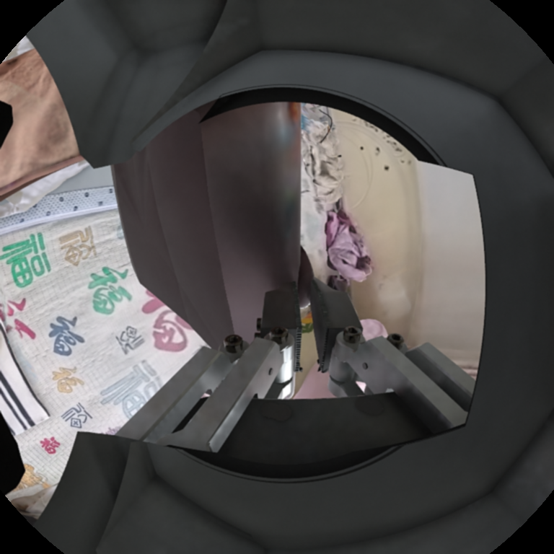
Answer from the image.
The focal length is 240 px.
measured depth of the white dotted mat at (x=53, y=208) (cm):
29.2
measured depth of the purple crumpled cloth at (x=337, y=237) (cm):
133.9
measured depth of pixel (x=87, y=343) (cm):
35.8
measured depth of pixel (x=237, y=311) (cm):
13.5
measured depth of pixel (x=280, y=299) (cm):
9.4
